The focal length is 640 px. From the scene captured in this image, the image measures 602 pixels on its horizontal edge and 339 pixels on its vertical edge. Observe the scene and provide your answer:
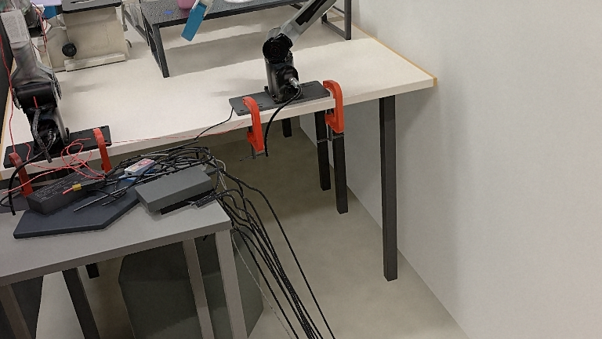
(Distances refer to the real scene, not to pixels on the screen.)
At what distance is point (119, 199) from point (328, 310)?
88.6cm

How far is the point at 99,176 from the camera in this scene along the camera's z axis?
1412mm

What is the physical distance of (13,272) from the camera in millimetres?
1205

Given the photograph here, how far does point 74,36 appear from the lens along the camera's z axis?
1.94m

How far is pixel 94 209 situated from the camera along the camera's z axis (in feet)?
4.42

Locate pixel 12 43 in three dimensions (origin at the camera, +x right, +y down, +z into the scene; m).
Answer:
(-0.607, -0.265, 1.345)

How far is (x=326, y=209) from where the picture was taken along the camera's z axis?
99.24 inches

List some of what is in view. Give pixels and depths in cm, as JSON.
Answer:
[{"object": "black stand", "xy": [154, 12], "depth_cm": 185.8}, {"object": "side table", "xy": [137, 236], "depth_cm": 127.5}]

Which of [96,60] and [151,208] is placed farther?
[96,60]

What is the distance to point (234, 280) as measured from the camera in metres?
1.38

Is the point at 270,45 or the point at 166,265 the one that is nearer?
the point at 270,45

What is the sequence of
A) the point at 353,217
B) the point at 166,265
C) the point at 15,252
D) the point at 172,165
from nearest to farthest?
the point at 15,252 → the point at 172,165 → the point at 166,265 → the point at 353,217

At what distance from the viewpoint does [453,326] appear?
1.91 meters

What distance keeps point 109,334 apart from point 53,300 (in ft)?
1.00

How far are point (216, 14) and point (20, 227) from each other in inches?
32.44

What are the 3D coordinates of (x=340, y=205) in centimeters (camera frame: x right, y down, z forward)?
(15.2, 13.7, 245.8)

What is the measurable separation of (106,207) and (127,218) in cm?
5.6

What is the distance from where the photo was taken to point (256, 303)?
1972mm
